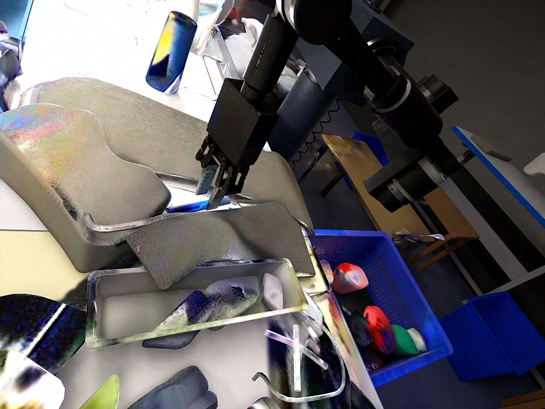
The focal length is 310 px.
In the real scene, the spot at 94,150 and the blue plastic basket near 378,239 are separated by 97.9 centimeters, point to point.
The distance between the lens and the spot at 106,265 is 42.9 centimeters.
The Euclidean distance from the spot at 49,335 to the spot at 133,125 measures 42.1 centimeters.
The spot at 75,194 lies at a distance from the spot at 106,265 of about 10.4 centimeters.
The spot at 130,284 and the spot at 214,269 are 11.2 centimeters apart.
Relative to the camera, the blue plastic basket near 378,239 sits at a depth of 114.8 centimeters.
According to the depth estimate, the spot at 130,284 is 40.4 centimeters from the camera.
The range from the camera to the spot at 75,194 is 39.9 centimeters.
